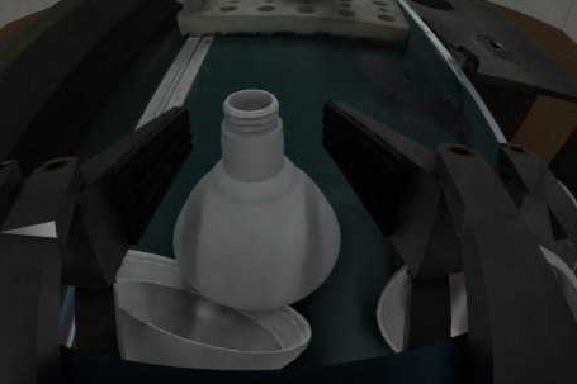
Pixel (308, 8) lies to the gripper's right.
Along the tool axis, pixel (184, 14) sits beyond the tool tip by 36.1 cm.
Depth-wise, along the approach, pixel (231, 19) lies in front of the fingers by 32.6 cm.
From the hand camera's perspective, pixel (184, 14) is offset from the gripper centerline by 10.4 cm up.
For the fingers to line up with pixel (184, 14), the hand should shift 11.6 cm to the left.
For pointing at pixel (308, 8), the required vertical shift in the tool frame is up.
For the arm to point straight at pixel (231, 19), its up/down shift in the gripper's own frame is 8.7 cm up.
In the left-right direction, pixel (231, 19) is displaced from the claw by 3.5 cm to the left.
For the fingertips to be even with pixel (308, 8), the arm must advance 33.8 cm.
